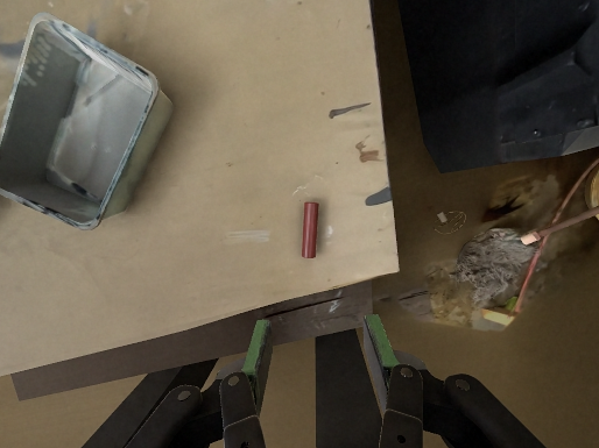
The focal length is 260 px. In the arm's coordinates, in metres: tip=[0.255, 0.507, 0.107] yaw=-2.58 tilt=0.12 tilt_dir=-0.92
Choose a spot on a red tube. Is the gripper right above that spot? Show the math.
Red tube: pixel (310, 229)
Going straight down, the gripper lands at: (315, 256)
Gap right in the image ≈ -0.003 m
Gap up in the image ≈ 0.038 m
Image right, in the arm's axes = (cos(yaw), sin(yaw)) = (cos(-2.58), sin(-2.58)) = (-0.846, -0.533)
Image up, in the arm's axes = (-sin(yaw), cos(yaw)) = (0.533, -0.846)
Move = gap right * image right + gap up * image up = -0.003 * (-0.846, -0.533) + 0.038 * (0.533, -0.846) = (0.023, -0.031) m
Target = tip + move = (0.255, 0.507) + (0.023, -0.031) = (0.278, 0.476) m
Length of the move = sqrt(0.023^2 + (-0.031)^2) = 0.039 m
Lined up (within 0.02 m)? 0.039 >= 0.02, so no
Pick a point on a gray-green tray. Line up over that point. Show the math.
Gray-green tray: pixel (82, 89)
Going straight down, the gripper lands at: (315, 256)
Gap right in the image ≈ -0.255 m
Gap up in the image ≈ 0.215 m
Image right, in the arm's axes = (cos(yaw), sin(yaw)) = (cos(-2.58), sin(-2.58)) = (-0.846, -0.533)
Image up, in the arm's axes = (-sin(yaw), cos(yaw)) = (0.533, -0.846)
Move = gap right * image right + gap up * image up = -0.255 * (-0.846, -0.533) + 0.215 * (0.533, -0.846) = (0.330, -0.046) m
Target = tip + move = (0.255, 0.507) + (0.330, -0.046) = (0.585, 0.461) m
Length of the move = sqrt(0.330^2 + (-0.046)^2) = 0.333 m
Lined up before moving (within 0.02 m)? 0.333 >= 0.02, so no
